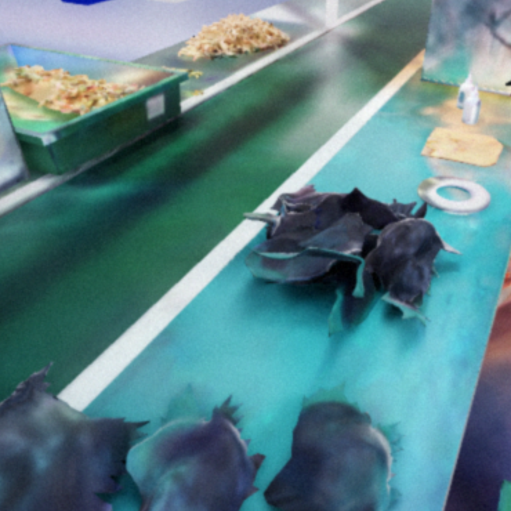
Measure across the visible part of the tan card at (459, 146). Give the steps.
Actual size ~ 16.2 cm
Edge pixels: (427, 140), (499, 154)
Apparent size = sqrt((499 - 427)**2 + (154 - 140)**2) = 73 px
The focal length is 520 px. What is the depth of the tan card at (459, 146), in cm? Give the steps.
Distance from the camera = focal length * actual size / apparent size = 520 * 16.2 / 73 = 115.4 cm
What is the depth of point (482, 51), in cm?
142.3
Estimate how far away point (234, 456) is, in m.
0.52
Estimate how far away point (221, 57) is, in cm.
167.1
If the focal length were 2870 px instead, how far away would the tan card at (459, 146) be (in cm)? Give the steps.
Distance from the camera = focal length * actual size / apparent size = 2870 * 16.2 / 73 = 636.9 cm
